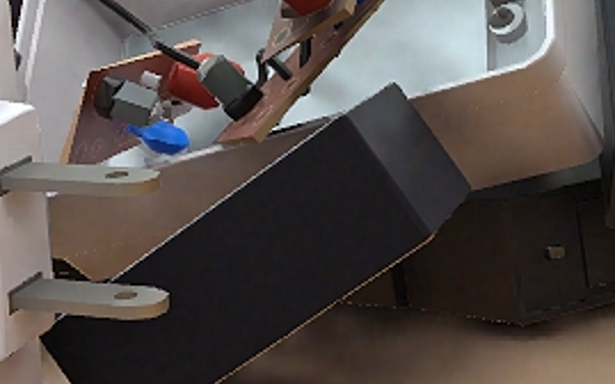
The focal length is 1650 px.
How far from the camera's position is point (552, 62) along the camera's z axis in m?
0.203

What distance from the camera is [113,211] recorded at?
23.3 cm

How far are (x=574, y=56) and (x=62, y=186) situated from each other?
0.264ft

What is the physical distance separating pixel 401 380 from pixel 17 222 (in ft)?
0.209

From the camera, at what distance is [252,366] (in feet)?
0.757

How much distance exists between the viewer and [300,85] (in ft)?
0.684

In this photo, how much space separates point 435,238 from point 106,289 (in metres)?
0.077

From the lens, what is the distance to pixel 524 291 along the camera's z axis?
223 millimetres

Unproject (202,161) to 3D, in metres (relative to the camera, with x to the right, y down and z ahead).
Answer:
(-0.014, -0.004, 0.221)

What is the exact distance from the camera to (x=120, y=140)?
0.773ft

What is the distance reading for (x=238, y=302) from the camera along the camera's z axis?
0.190 m

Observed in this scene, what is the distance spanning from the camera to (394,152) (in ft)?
0.623

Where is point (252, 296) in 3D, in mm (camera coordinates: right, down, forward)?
(-6, 12, 190)

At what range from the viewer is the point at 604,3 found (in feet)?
0.750

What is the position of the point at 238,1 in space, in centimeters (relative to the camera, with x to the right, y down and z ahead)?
(-1.1, -3.1, 26.9)
